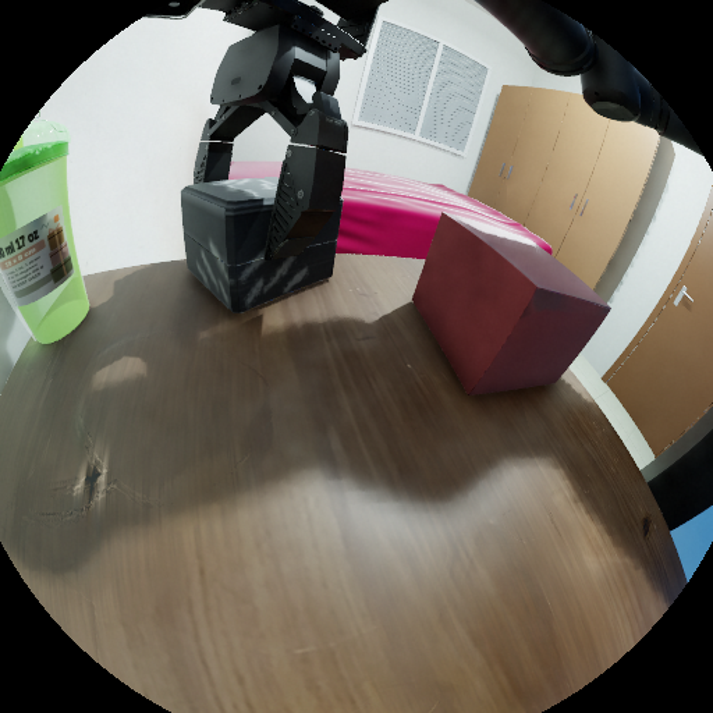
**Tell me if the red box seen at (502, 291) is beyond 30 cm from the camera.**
no

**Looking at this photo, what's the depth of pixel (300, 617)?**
Roughly 7.0 cm from the viewpoint.

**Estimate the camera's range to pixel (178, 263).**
Roughly 22.6 cm from the viewpoint.

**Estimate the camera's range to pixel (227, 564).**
Maybe 8.0 cm.

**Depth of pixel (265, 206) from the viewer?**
Around 14.7 cm.

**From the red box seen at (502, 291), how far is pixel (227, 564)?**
Roughly 18.8 cm in a straight line.

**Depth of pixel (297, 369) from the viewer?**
Close to 16.2 cm.

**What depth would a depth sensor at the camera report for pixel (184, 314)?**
Depth: 17.7 cm.

